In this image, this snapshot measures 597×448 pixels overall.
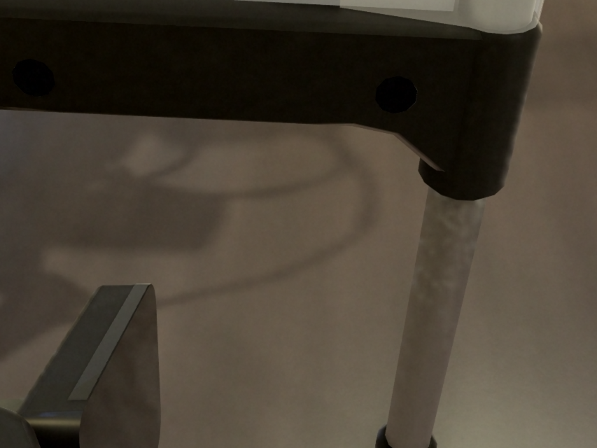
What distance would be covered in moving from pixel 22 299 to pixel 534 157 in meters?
0.249

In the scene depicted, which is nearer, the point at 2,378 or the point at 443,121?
the point at 443,121

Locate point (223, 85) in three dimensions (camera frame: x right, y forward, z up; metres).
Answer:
(-0.015, 0.163, 0.027)

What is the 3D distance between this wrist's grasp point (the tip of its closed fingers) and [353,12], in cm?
7.4

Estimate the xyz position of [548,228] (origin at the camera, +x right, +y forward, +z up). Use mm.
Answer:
(111, 367, -2)

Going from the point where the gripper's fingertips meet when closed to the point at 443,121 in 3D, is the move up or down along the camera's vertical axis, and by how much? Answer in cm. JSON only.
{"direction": "up", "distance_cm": 3.6}

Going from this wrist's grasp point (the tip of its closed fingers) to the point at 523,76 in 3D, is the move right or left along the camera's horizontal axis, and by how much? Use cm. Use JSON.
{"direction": "right", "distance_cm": 3.1}

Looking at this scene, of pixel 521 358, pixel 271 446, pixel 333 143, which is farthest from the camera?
pixel 333 143

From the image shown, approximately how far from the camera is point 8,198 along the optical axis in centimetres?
37.5

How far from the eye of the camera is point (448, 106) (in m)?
0.165

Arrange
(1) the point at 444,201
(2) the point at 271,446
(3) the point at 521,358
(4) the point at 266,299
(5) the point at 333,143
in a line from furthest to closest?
(5) the point at 333,143 → (4) the point at 266,299 → (3) the point at 521,358 → (2) the point at 271,446 → (1) the point at 444,201

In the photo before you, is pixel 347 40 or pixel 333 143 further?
pixel 333 143

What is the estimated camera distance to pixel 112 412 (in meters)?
0.079

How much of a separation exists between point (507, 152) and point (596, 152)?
266mm

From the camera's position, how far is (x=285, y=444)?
0.899 ft

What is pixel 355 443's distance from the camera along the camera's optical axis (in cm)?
27.5

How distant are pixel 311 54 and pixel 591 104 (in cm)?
33.7

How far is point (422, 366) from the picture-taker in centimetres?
21.7

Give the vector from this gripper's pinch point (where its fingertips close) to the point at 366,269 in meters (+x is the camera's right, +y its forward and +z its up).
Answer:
(0.016, 0.232, -0.003)

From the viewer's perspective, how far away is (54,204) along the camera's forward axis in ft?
1.222

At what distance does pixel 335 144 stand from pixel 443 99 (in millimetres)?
254

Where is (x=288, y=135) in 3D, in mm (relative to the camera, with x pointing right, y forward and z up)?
(-5, 422, 45)

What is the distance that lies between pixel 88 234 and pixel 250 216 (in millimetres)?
71

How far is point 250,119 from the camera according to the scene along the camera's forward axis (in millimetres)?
168

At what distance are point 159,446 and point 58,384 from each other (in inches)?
8.23

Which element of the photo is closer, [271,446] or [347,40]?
[347,40]

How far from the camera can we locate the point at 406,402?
0.747 feet
